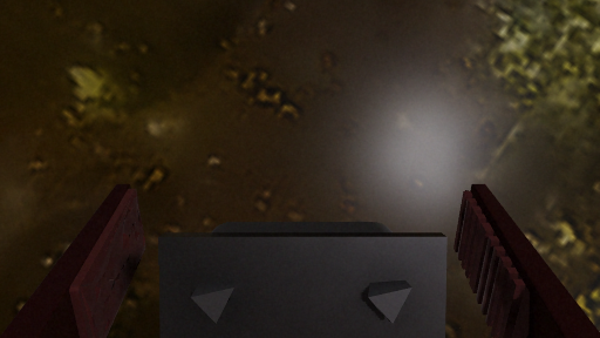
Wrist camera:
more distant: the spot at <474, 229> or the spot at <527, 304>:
The spot at <474, 229>.
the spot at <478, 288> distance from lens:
13.2 cm.
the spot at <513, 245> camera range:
12.0 cm.
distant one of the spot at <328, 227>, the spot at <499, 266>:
The spot at <499, 266>.
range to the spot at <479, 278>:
13.1 cm.
